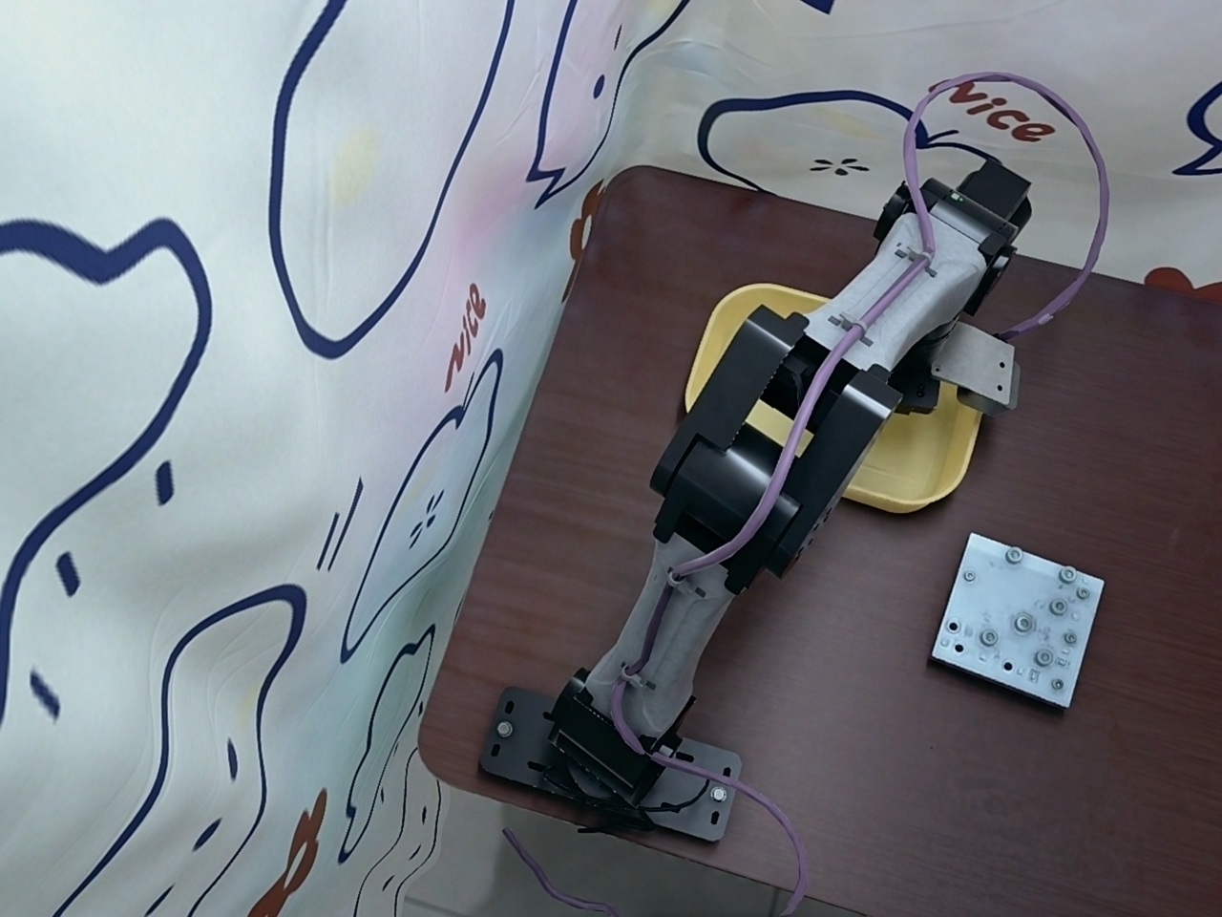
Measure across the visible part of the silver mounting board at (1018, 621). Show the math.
Actual size ≈ 11.4 cm
Endpoints: (948, 596), (1086, 646)
Size in pixels = √((1086 − 948)² + (646 − 596)²) = 147 px
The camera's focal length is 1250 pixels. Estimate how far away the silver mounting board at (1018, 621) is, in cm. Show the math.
Distance from the camera = focal length × actual size / size in pixels = 1250 × 11.4 / 147 = 96.9 cm
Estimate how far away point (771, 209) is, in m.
1.179
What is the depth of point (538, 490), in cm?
109.6
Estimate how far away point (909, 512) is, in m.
1.077
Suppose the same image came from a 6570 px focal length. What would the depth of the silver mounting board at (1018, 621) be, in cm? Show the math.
Distance from the camera = focal length × actual size / size in pixels = 6570 × 11.4 / 147 = 509.5 cm
